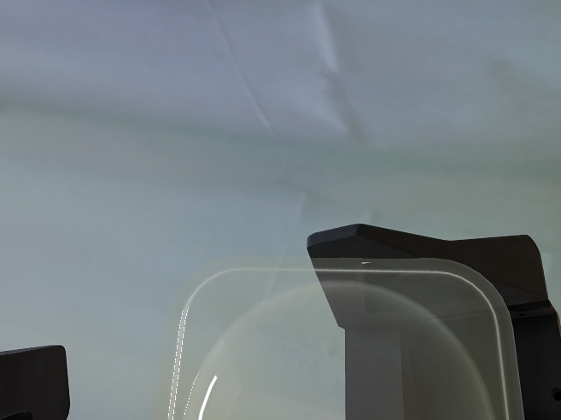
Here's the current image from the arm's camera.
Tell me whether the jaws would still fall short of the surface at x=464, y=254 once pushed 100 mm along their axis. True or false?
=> False.
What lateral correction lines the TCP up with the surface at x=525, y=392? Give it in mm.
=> right by 64
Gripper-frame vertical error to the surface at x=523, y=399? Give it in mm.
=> down by 43
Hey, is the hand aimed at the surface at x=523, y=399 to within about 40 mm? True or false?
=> False.
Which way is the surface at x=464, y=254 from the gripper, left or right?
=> right
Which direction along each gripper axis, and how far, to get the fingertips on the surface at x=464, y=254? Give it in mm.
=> right by 37, then up by 13, then forward by 40
